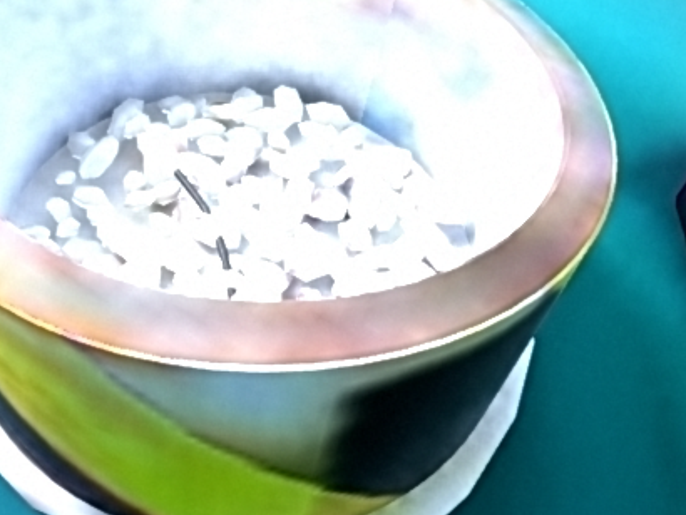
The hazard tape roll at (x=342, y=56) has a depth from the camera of 12.3 cm.
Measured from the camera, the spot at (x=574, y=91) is 8.7 cm away.
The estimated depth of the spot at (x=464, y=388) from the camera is 7.0 cm.
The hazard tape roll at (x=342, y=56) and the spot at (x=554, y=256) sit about 7.0 cm from each other.
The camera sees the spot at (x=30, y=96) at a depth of 10.1 cm.
